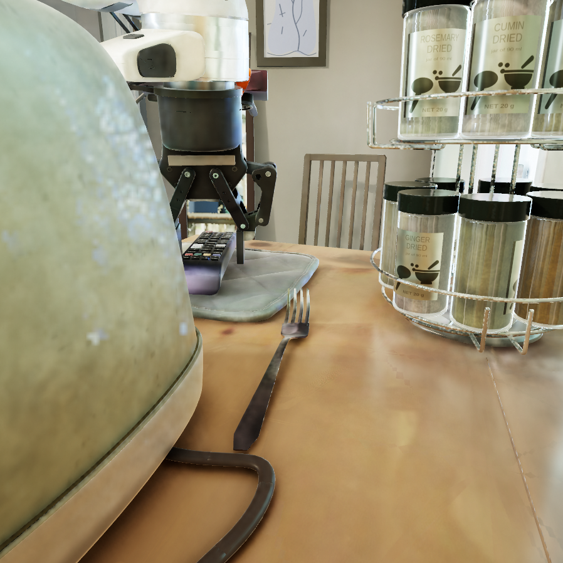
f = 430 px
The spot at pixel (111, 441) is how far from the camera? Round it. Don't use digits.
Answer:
sixteen centimetres
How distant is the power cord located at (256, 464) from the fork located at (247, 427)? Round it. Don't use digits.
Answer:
three centimetres
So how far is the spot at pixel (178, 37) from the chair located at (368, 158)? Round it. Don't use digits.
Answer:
one hundred sixty-seven centimetres
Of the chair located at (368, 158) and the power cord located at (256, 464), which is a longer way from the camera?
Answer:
the chair
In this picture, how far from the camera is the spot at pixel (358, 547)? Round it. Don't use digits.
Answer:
sixteen centimetres
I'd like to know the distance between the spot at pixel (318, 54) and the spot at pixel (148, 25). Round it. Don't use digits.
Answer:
one hundred ninety-five centimetres
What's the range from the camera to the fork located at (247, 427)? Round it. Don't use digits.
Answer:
twenty-three centimetres
